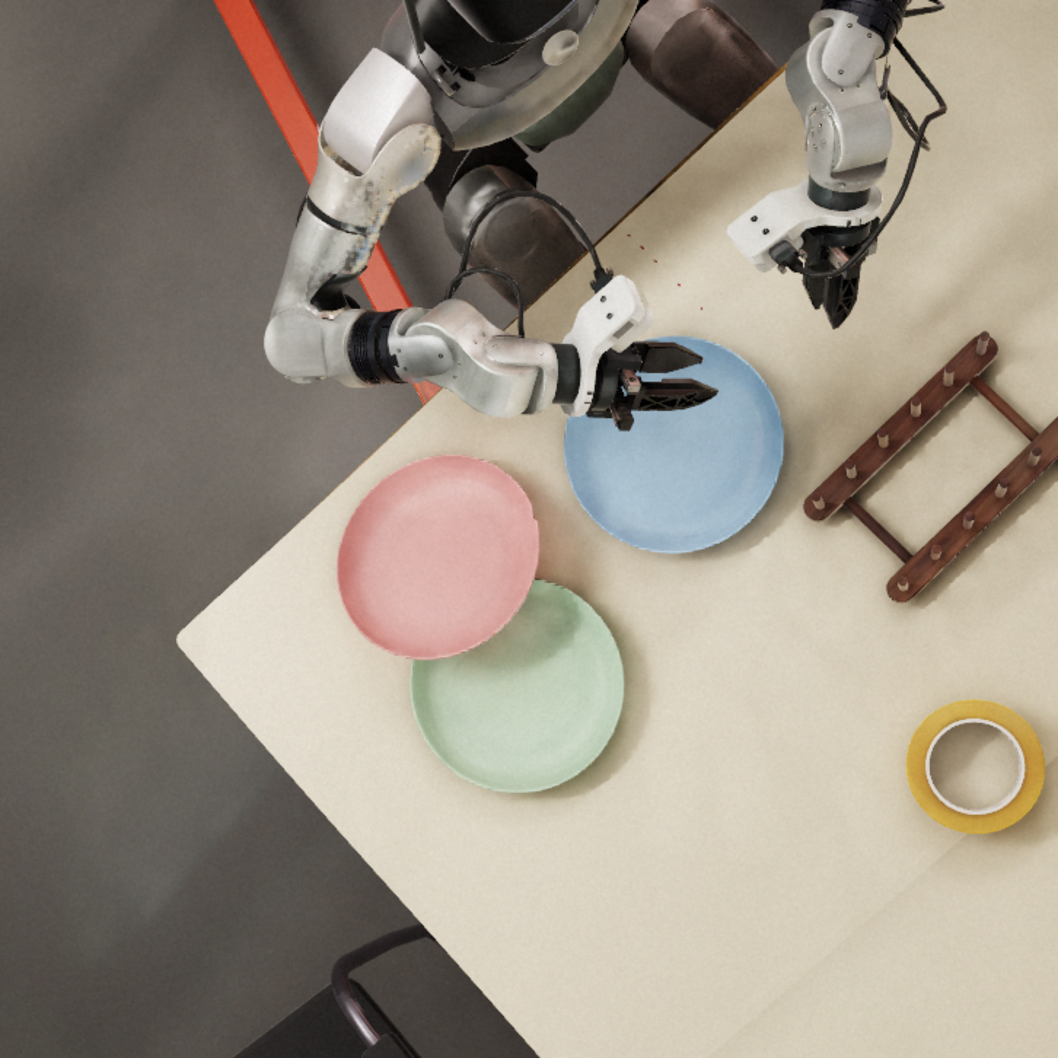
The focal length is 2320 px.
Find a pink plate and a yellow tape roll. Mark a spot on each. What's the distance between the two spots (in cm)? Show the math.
Pink plate: pixel (439, 529), depth ≈ 209.9 cm
Yellow tape roll: pixel (930, 727), depth ≈ 195.6 cm
Gap in the image plane ≈ 44.0 cm
Depth gap = 209.9 − 195.6 = 14.3 cm
Straight-line distance = √(gap in the image plane² + depth gap²) = √(44.0² + 14.3²) = 46.3 cm
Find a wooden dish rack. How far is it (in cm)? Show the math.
Position in the image: (990, 499)
Opposite edges: (890, 417), (992, 523)
Span in the image = √((992 − 890)² + (523 − 417)²) = 147 px
Real span ≈ 12.5 cm
Distance from the camera = focal length × real span / span in the image = 2320 × 12.5 / 147 = 197.3 cm
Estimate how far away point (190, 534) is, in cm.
297.9
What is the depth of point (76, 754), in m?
3.00
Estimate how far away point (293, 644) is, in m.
2.14
